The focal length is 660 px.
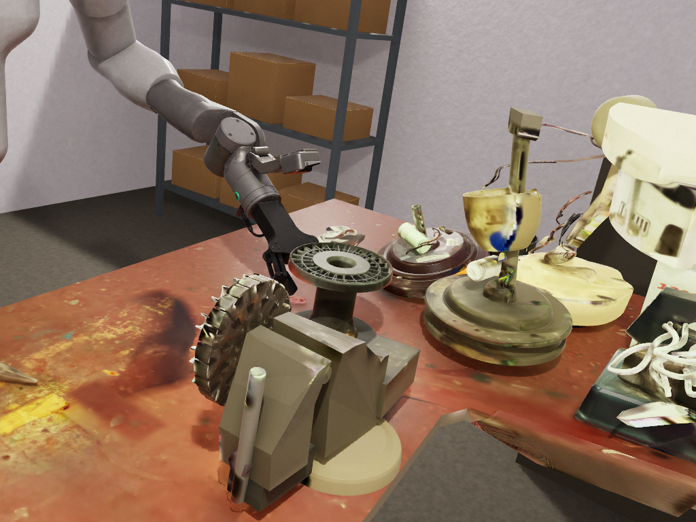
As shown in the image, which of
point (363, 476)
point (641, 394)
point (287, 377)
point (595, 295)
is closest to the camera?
point (287, 377)

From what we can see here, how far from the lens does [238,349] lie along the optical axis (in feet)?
1.984

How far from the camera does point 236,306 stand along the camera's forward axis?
591 mm

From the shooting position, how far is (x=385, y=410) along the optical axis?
28.27 inches

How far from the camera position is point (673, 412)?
29.73 inches

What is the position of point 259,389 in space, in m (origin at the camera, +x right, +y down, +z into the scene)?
(-0.071, 0.103, 0.530)

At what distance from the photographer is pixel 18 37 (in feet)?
2.583

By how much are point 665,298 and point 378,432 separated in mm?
393

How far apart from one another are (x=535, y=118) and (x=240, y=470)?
55.1 cm

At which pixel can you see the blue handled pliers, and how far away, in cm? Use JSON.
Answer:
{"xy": [5, 370], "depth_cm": 73.8}

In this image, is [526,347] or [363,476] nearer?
[363,476]

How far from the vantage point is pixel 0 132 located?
32.22 inches

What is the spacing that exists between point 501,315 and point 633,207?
0.236 meters

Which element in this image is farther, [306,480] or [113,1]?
[113,1]

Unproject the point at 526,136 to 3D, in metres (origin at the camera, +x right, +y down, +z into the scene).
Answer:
(0.227, -0.159, 0.840)

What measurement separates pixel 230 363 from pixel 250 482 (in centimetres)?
10.6

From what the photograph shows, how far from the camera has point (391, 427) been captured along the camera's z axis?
0.731 metres

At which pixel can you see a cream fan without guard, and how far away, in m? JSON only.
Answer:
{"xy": [562, 273], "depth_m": 1.070}

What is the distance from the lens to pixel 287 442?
57.2cm
